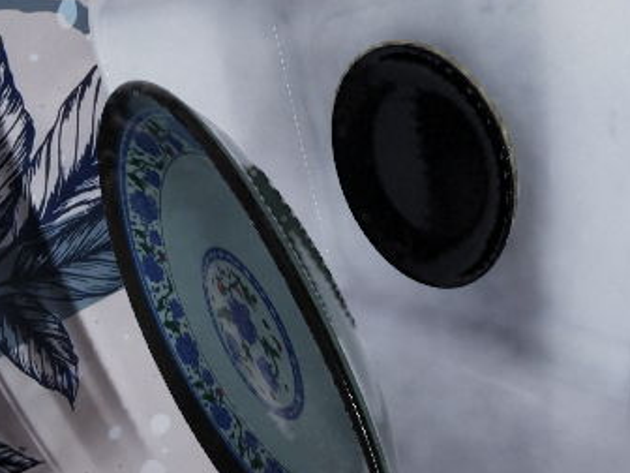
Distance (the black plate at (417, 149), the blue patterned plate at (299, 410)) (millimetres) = 215
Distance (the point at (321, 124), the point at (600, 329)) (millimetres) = 252
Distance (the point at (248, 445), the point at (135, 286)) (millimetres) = 74
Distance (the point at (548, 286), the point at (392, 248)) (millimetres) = 112
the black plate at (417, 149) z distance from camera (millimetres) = 309
